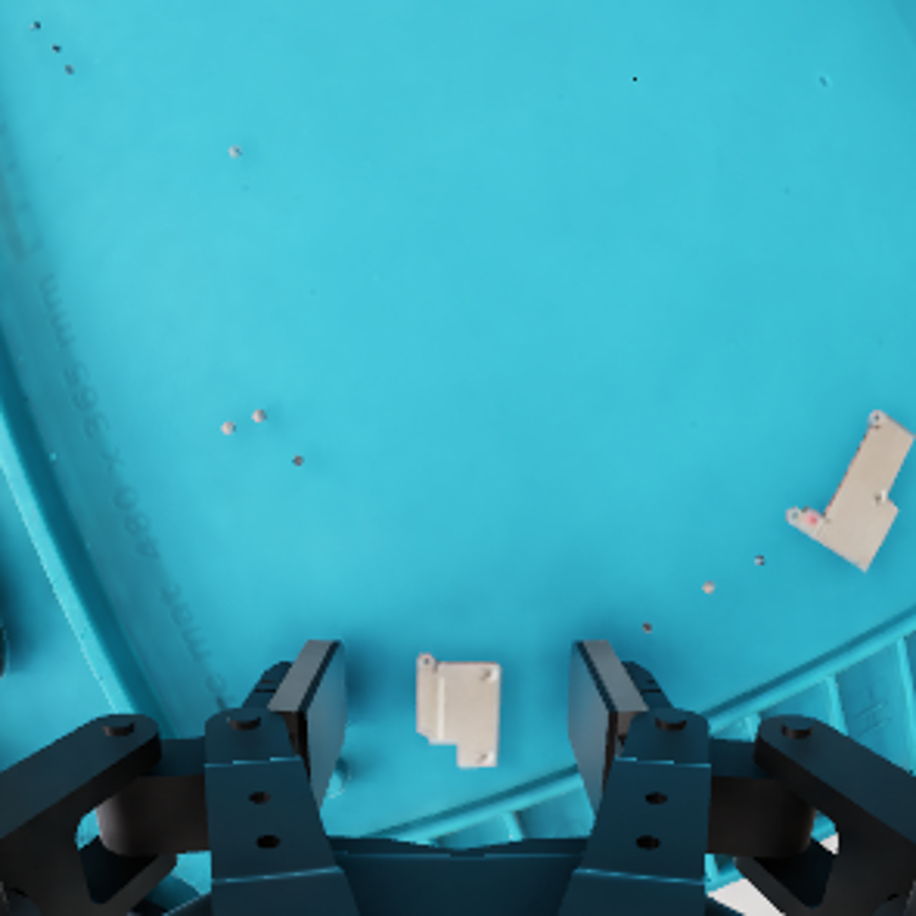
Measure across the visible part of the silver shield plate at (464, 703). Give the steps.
Actual span ≈ 1.7 cm
Edges: (416, 708), (499, 711)
Apparent span = √((499 - 416)² + (711 - 708)²) = 83 px
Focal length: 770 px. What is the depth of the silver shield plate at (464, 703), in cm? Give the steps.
Distance from the camera = focal length × actual span / apparent span = 770 × 1.7 / 83 = 15.8 cm
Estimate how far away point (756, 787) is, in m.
0.094
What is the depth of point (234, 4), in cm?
14.2
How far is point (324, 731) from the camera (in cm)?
12.7
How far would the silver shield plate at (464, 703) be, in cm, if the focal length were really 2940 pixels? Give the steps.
Distance from the camera = focal length × actual span / apparent span = 2940 × 1.7 / 83 = 60.2 cm
